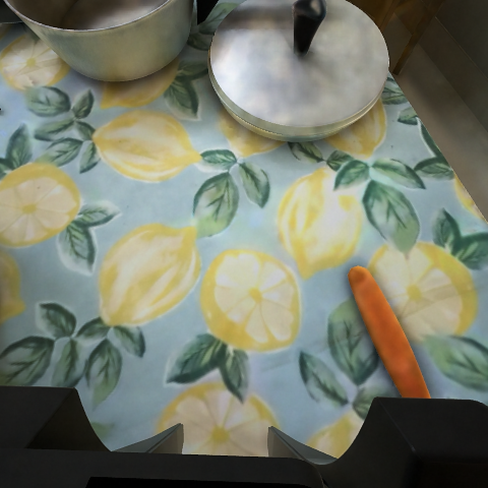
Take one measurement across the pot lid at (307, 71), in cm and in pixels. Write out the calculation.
Physical span ≈ 14.8 cm
Endpoints: (208, 71), (388, 71)
Apparent span = 388 - 208 = 180 px
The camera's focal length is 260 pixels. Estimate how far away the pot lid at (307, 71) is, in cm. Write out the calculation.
Depth = focal length × physical span / apparent span = 260 × 14.8 / 180 = 21.4 cm
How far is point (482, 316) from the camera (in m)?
0.187
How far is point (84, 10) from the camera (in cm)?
27.1
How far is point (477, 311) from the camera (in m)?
0.188
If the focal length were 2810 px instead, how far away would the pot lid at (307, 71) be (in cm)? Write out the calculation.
Depth = focal length × physical span / apparent span = 2810 × 14.8 / 180 = 231.0 cm
